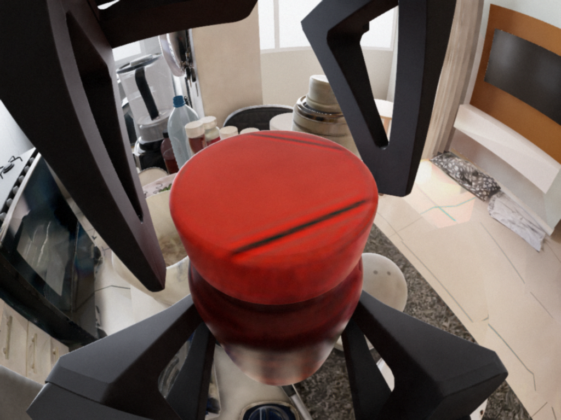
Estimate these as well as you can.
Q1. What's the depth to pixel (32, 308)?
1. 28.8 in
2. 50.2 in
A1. 1. 28.8 in

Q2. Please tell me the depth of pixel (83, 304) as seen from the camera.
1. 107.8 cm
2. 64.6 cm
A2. 1. 107.8 cm

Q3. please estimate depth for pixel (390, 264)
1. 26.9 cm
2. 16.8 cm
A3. 1. 26.9 cm

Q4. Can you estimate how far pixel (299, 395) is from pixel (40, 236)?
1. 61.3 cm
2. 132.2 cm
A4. 2. 132.2 cm

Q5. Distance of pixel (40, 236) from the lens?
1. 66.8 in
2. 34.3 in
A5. 2. 34.3 in

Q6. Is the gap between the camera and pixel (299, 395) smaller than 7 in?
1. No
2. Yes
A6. 1. No

